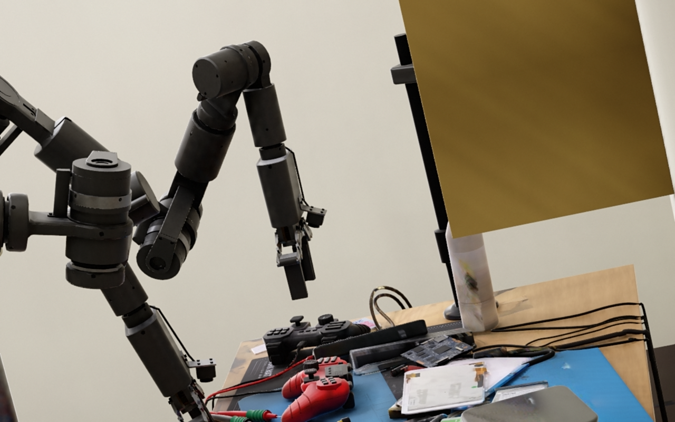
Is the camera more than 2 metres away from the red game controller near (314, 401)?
Yes.
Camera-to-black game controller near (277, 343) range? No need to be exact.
Approximately 3.5 metres.
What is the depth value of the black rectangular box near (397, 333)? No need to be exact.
It's about 3.4 metres away.
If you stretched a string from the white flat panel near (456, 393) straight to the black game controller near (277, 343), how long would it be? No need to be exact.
Somewhere around 0.5 metres.
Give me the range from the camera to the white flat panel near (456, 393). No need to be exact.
3.1 metres, roughly.
